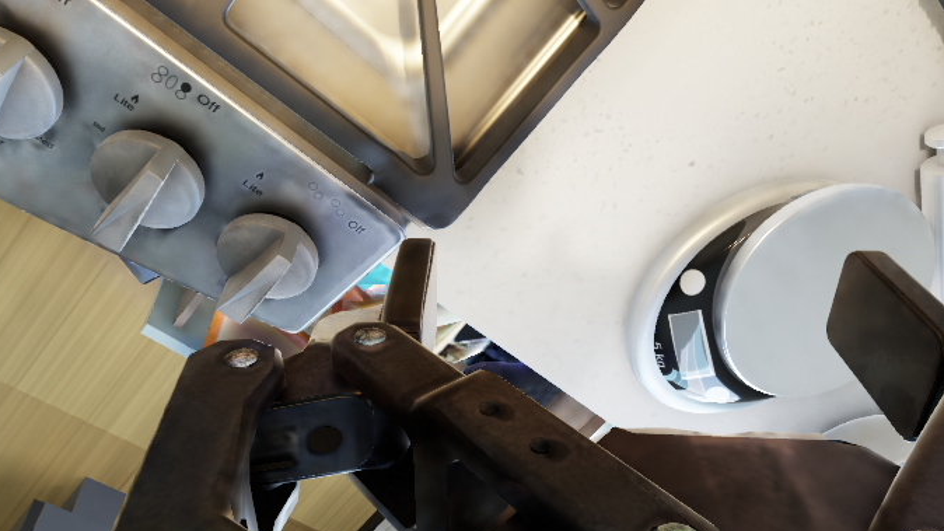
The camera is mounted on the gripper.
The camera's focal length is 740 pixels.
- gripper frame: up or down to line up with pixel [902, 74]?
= down
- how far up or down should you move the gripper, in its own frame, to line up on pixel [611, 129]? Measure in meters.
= 0.044 down
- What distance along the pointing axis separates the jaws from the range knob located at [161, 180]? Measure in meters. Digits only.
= 0.156
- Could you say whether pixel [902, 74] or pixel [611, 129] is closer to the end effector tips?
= pixel [611, 129]
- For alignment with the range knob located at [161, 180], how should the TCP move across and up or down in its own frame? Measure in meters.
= 0.176 left, then 0.038 down
